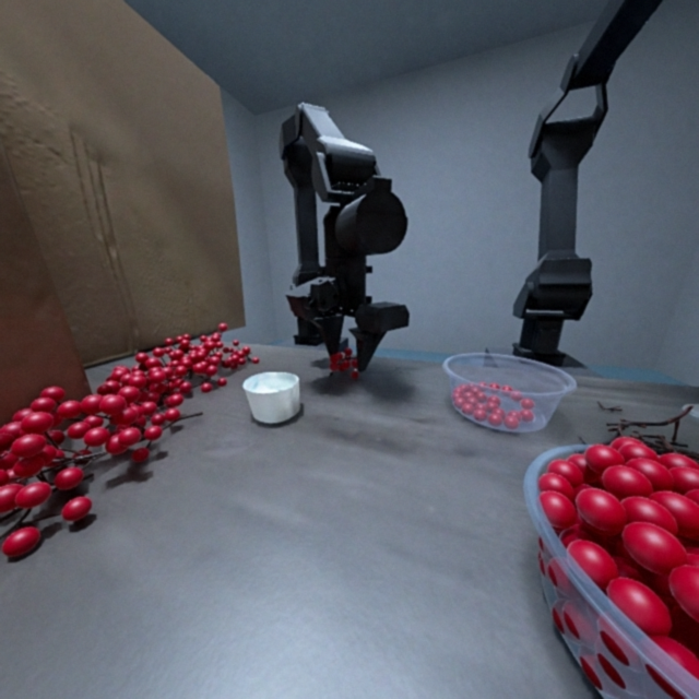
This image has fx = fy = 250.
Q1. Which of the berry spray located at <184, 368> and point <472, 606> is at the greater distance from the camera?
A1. berry spray located at <184, 368>

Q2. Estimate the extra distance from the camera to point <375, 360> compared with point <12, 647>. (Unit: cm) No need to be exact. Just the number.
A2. 35

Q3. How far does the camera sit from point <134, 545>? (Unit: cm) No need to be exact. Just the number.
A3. 15

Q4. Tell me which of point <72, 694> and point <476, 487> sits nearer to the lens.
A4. point <72, 694>

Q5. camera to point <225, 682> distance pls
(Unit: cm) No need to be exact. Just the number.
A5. 10

